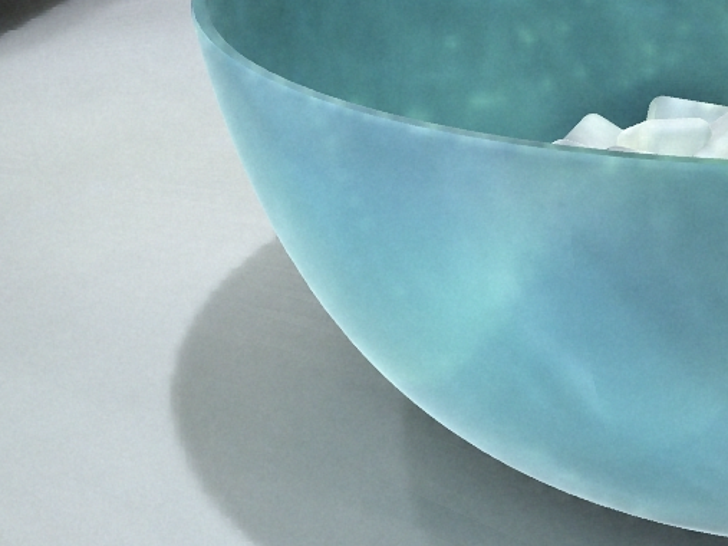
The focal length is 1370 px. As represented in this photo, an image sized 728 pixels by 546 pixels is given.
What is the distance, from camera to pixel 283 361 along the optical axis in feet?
0.777

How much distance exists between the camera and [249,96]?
0.162 meters

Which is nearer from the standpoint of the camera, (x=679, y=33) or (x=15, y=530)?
(x=15, y=530)

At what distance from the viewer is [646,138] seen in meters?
0.222

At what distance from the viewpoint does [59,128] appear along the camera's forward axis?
0.354m

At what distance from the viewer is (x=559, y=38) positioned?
27.6 cm

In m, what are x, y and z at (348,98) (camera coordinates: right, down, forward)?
(-0.003, -0.031, 0.244)

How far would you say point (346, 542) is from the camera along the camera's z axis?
7.49 inches

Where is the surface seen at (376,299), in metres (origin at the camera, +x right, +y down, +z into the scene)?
(0.002, 0.003, 0.162)

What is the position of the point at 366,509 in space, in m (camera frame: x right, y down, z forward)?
(0.000, 0.034, 0.197)

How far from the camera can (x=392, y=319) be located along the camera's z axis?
16.2 centimetres

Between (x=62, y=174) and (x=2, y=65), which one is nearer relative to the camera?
(x=62, y=174)

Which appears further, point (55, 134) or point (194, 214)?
point (55, 134)

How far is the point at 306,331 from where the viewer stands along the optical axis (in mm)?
246

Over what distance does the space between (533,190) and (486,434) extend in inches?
1.84

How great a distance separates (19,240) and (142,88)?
9.7 cm

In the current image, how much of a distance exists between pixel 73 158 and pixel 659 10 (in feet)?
0.474

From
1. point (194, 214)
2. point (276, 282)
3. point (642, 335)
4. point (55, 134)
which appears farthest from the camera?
point (55, 134)

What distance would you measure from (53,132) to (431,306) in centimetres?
22.0

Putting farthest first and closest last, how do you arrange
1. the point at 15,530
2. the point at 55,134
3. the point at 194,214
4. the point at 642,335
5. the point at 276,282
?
the point at 55,134
the point at 194,214
the point at 276,282
the point at 15,530
the point at 642,335

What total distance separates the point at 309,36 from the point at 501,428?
0.097 meters

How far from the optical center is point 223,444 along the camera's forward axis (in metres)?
0.215

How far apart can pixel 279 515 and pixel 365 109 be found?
76mm
